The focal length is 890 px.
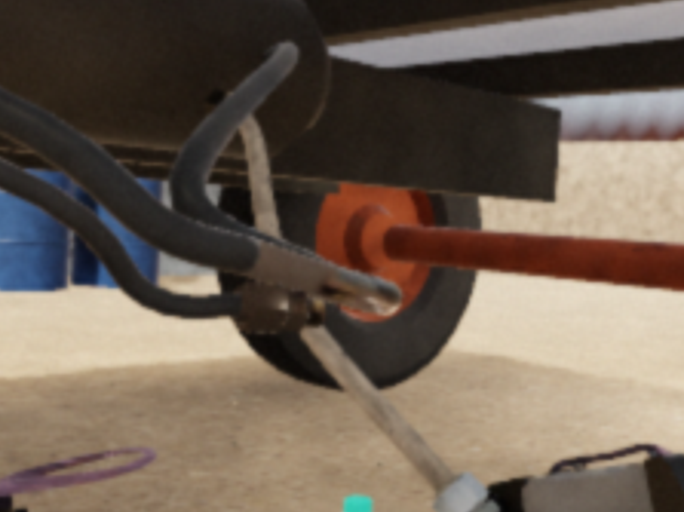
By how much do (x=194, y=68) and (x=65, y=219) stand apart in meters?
0.47

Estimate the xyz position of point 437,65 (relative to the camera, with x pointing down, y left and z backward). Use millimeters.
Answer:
(-444, -225, -2056)

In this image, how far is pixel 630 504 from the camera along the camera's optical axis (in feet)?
2.40

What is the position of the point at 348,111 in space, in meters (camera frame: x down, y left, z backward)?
(-0.260, -0.015, -1.610)

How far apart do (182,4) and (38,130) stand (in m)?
0.45

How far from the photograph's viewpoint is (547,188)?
6.622 feet

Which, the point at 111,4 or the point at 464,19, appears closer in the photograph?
the point at 111,4

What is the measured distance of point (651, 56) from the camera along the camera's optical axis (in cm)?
162.8

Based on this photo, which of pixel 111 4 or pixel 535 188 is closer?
pixel 111 4

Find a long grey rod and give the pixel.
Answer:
(403,443)

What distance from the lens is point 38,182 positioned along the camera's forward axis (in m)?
0.33

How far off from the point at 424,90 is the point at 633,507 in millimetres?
1145

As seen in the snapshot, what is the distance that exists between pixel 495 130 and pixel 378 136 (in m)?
0.34

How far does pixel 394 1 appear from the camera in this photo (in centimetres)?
130.3

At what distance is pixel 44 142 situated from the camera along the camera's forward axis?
351 mm

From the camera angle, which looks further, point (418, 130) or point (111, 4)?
point (418, 130)

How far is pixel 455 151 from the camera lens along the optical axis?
5.917ft

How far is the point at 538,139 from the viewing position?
198.2 cm
